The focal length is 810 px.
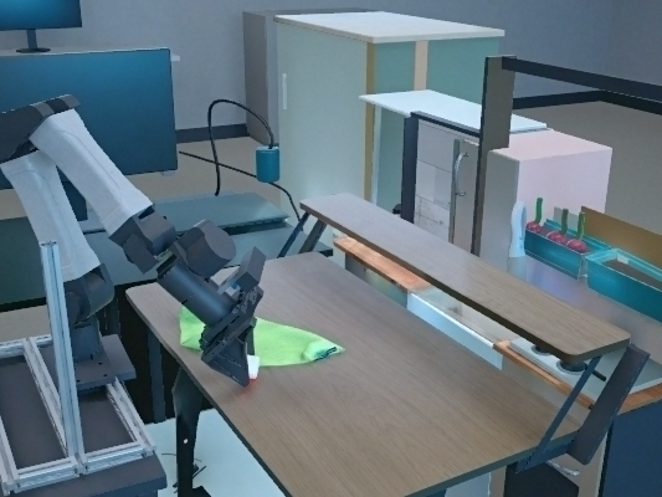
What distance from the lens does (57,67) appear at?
2012 mm

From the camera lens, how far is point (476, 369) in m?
1.29

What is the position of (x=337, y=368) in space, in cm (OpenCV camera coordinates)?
(1.0, 19.2, 128.9)

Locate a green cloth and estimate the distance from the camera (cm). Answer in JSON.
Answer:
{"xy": [306, 348], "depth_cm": 132.2}

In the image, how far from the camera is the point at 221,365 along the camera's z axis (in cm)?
119.0

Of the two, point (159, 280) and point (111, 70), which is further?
point (111, 70)

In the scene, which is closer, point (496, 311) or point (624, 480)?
point (496, 311)

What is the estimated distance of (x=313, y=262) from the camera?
171.2 cm

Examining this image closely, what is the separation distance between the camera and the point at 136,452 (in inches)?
41.99

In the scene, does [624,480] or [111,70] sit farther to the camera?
[111,70]

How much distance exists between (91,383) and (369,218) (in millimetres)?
642

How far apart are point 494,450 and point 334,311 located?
0.48 metres

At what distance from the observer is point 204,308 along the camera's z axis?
1165 millimetres

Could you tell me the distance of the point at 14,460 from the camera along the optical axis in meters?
1.07

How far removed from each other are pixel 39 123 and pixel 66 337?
31.9cm

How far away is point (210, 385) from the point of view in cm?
123.7

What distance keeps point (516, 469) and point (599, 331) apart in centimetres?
22.7

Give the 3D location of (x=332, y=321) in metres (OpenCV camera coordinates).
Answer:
(0.002, 0.131, 1.449)
